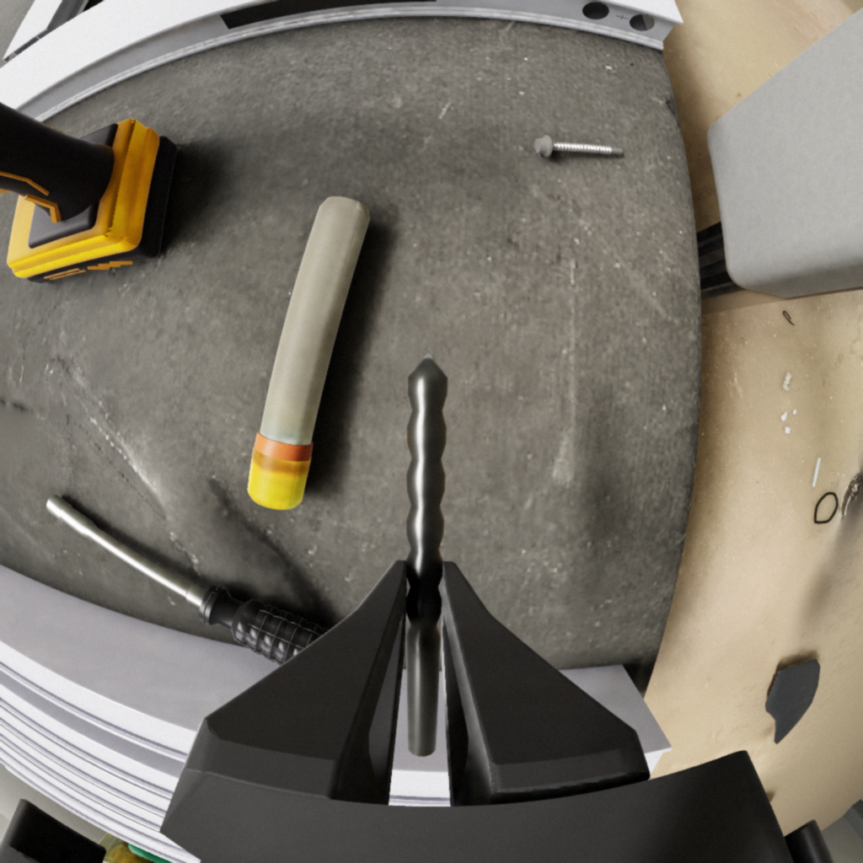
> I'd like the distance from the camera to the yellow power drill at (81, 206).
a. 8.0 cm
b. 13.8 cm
b
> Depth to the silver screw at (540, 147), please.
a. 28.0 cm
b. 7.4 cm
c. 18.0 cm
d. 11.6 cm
c
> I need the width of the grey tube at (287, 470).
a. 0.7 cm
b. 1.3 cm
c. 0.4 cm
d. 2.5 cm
d
